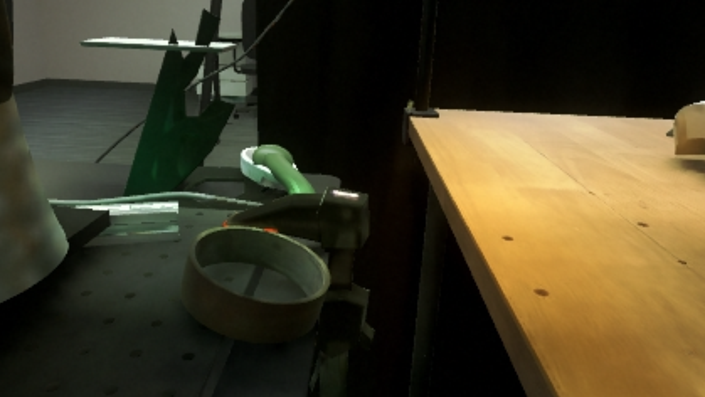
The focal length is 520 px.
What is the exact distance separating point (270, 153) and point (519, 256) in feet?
0.840

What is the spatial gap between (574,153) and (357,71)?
1.395 feet

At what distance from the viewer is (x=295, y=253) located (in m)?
0.332

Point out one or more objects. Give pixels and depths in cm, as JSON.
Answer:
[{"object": "tape roll", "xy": [268, 315], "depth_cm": 26.4}, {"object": "green handle", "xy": [254, 162], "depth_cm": 50.3}]

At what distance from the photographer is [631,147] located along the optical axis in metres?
0.701

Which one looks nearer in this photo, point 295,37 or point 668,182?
point 668,182

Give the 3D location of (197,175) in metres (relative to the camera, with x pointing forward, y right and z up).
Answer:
(0.535, -0.160, 0.024)

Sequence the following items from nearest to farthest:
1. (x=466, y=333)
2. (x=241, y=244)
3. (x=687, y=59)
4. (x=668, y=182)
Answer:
(x=241, y=244) → (x=668, y=182) → (x=687, y=59) → (x=466, y=333)

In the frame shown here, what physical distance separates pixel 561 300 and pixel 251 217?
0.216 metres

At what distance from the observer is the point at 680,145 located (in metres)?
0.624

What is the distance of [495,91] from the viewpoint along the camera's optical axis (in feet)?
3.134

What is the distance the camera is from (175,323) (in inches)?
10.83

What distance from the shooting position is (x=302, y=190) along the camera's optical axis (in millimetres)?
460

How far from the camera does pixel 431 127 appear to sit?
76.7 centimetres

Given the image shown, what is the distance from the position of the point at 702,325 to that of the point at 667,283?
4.9cm

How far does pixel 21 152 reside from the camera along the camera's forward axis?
0.256 metres

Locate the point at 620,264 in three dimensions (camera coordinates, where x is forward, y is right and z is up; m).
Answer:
(0.358, 0.186, -0.046)

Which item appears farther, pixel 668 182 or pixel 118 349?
pixel 668 182
